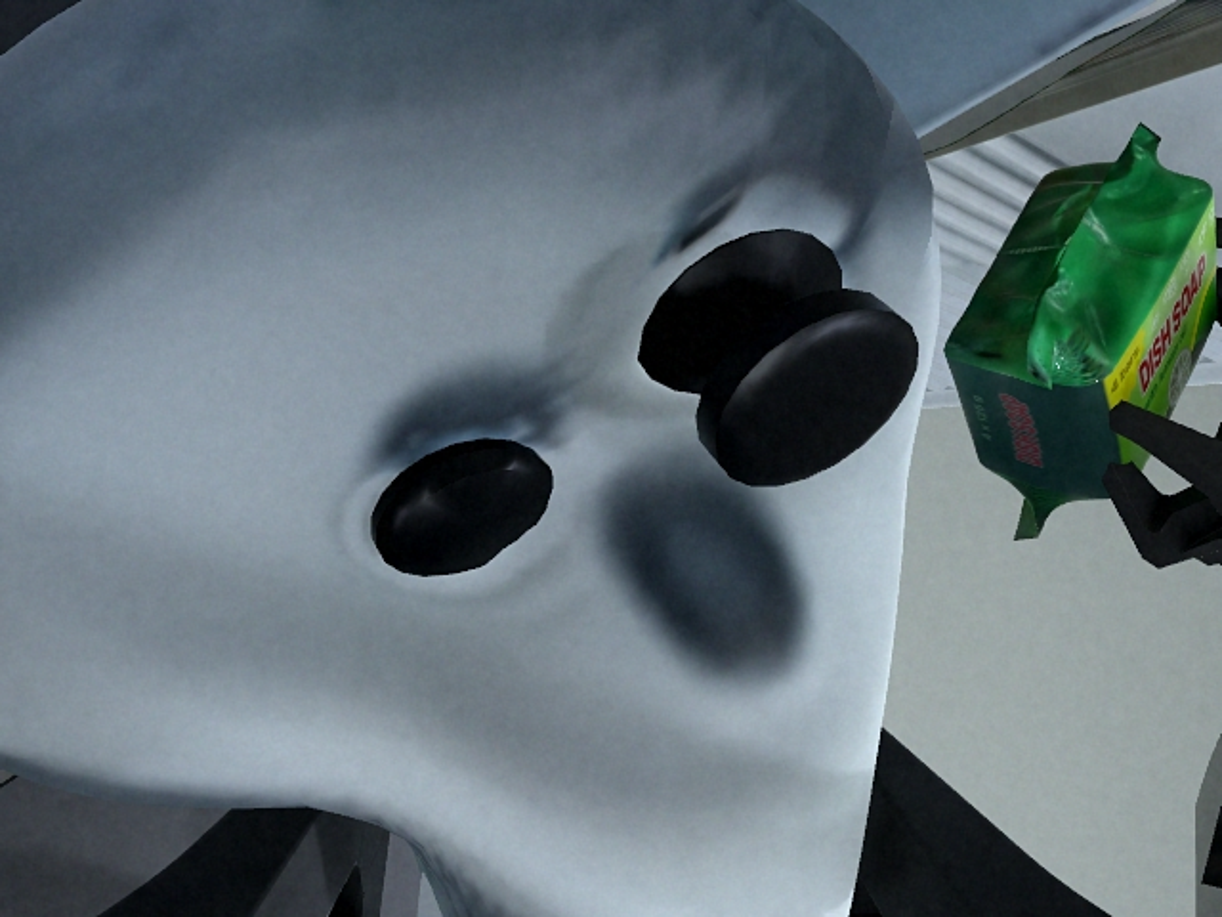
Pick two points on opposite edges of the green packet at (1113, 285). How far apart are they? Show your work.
Actual span ≈ 12.7 cm
Endpoints: (1002, 477), (1178, 174)
Span in the image = √((1178 − 1002)² + (477 − 174)²) = 350 px
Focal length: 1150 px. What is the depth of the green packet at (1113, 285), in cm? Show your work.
Depth = focal length × actual span ÷ span in the image = 1150 × 12.7 ÷ 350 = 41.7 cm
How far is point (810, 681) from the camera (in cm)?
6.9
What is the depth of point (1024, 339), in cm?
39.3
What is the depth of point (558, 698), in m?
0.065
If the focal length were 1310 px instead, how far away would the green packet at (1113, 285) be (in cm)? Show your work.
Depth = focal length × actual span ÷ span in the image = 1310 × 12.7 ÷ 350 = 47.5 cm
